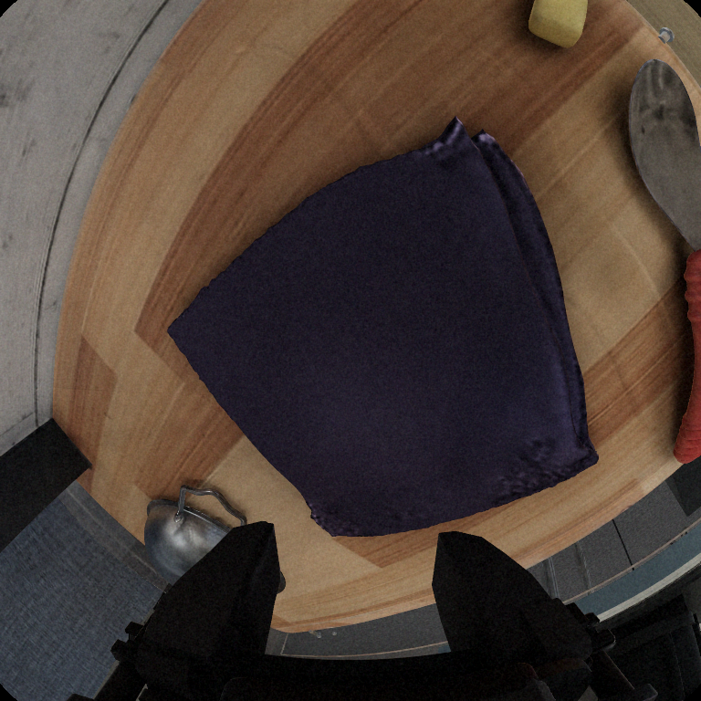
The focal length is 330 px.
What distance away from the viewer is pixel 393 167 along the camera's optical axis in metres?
0.065

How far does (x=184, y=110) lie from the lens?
76 mm

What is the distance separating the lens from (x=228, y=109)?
74 millimetres

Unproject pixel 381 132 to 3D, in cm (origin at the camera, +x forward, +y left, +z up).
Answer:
(7.1, -0.8, 5.4)

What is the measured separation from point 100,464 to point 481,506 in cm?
21.6

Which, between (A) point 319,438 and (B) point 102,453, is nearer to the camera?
(A) point 319,438

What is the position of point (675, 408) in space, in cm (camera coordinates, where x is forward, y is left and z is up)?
(7.7, -11.6, -2.1)

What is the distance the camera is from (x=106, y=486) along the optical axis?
0.175 m

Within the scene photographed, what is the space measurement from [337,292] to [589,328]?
7.1 cm

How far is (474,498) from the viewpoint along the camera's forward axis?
0.098 metres

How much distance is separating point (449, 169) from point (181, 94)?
0.086 meters

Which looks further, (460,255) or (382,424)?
(382,424)

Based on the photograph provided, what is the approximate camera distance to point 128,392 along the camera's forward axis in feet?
0.415

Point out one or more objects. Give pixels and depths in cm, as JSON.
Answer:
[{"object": "dark purple cloth", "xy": [422, 280], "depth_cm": 7.5}, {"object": "silver vessel", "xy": [183, 524], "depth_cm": 14.2}]

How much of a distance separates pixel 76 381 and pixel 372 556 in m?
0.177

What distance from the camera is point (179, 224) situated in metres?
0.091

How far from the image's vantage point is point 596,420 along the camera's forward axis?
86 mm
